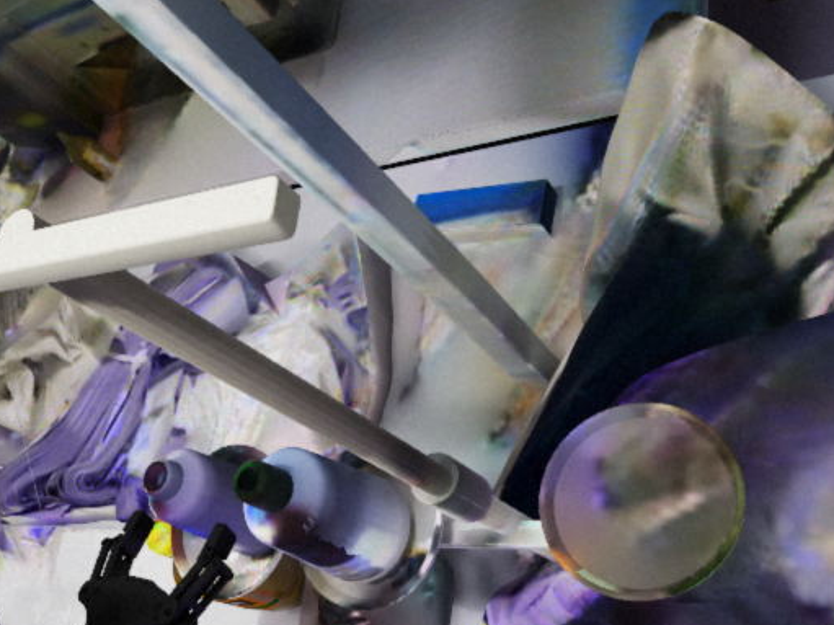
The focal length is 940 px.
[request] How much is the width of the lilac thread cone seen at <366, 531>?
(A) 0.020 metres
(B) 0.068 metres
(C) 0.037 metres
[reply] B
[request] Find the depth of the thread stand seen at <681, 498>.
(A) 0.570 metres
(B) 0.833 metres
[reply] A
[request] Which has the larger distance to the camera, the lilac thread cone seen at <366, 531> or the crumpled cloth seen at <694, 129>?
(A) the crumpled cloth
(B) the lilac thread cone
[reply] A
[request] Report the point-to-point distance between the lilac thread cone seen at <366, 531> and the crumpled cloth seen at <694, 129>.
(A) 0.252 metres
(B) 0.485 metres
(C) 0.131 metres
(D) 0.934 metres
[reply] B
